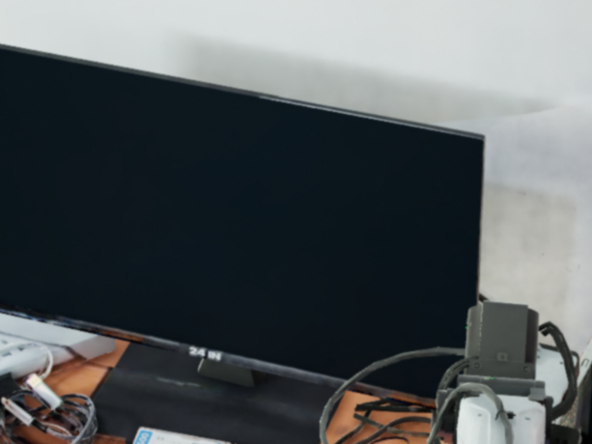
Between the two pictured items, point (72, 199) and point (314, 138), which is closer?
point (314, 138)

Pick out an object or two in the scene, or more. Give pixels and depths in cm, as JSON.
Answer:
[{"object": "grey coiled cables", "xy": [92, 427], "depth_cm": 227.3}, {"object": "dark grey cable", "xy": [426, 420], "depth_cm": 230.7}]

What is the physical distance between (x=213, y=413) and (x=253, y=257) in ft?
0.681

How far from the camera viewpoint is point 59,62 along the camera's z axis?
214.1 centimetres

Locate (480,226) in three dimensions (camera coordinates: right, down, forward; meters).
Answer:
(0.166, 0.004, 2.081)

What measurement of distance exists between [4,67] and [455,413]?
65.8 centimetres

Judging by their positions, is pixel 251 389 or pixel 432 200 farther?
pixel 251 389

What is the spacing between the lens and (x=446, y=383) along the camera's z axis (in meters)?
1.797

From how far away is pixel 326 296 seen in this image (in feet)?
7.164

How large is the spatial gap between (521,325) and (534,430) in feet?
0.522

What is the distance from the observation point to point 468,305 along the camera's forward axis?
213.2cm

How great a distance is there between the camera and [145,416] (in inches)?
90.91

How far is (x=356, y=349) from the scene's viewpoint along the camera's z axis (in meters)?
2.207

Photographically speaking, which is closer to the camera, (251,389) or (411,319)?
(411,319)

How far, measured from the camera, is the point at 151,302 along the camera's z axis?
226.3 centimetres

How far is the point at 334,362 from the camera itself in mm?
2225

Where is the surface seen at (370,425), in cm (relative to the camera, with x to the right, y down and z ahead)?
(7.4, 20.2, 230.4)

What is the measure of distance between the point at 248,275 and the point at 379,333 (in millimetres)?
136
